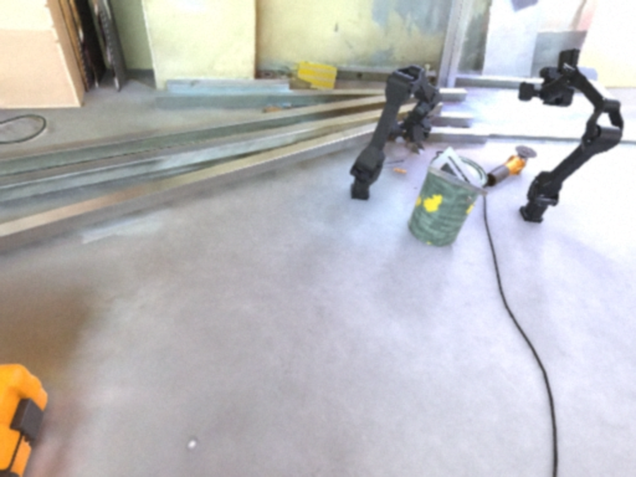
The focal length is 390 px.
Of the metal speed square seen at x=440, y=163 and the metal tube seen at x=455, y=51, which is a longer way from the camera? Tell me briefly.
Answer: The metal tube.
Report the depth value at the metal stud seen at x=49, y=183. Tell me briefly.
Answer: 116 centimeters.
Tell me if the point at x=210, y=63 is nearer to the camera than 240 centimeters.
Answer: Yes
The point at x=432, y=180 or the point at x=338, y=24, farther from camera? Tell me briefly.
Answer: the point at x=338, y=24
